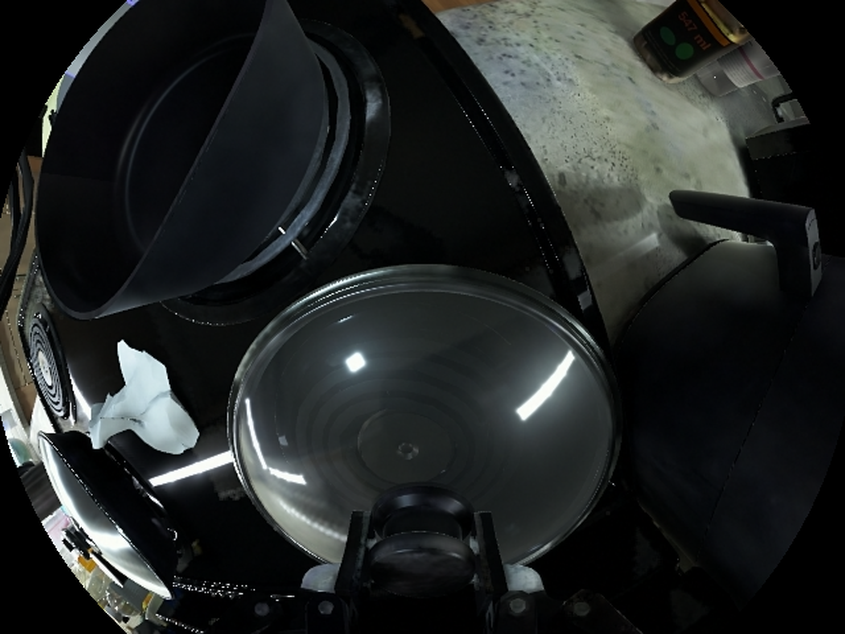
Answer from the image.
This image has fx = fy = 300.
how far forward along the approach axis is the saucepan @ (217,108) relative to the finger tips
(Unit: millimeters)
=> about 72 mm
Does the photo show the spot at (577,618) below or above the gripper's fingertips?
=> below
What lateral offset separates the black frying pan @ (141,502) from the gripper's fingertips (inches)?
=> left: 12.1 in
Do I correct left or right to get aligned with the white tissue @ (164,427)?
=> left
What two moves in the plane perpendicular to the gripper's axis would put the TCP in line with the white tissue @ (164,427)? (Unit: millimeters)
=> left: 207 mm; down: 19 mm
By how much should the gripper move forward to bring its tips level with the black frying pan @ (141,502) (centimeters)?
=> about 5.2 cm
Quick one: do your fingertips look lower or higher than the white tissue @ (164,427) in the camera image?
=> lower
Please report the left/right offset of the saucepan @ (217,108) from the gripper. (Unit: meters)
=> left: 0.132 m
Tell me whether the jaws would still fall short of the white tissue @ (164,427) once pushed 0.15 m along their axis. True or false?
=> false
